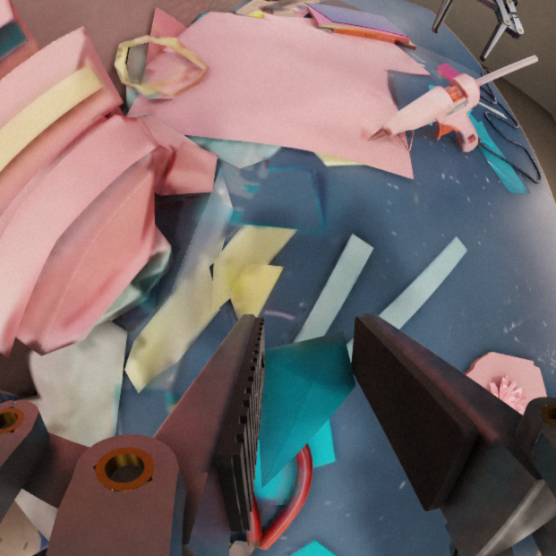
camera-to-light blue paper strip at pixel (336,286) distance: 18.0 cm
camera-to-teal folded paper at pixel (319,373) distance: 8.9 cm
camera-to-yellow paper scrap at pixel (244,295) distance: 17.5 cm
camera-to-spot at (257,160) distance: 21.5 cm
